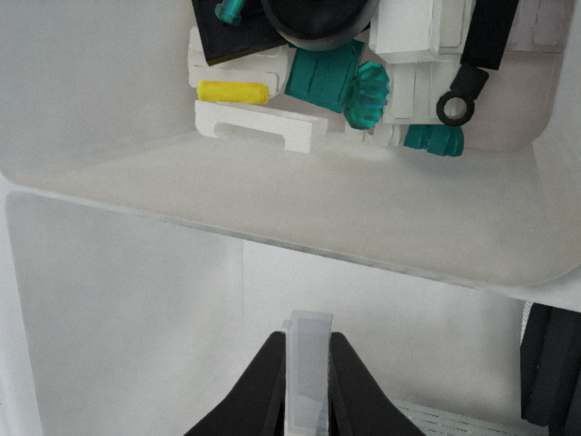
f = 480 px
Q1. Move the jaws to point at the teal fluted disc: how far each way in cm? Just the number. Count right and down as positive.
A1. 1.4, -5.7

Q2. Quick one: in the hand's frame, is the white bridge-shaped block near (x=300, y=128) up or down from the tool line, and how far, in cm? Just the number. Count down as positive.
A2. -4.9

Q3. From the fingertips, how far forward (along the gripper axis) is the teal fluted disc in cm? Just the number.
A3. 2.0

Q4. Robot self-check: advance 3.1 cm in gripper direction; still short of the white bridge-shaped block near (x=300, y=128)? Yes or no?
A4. no

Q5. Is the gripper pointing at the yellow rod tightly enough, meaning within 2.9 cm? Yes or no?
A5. no

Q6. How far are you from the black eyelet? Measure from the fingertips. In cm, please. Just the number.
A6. 7.0

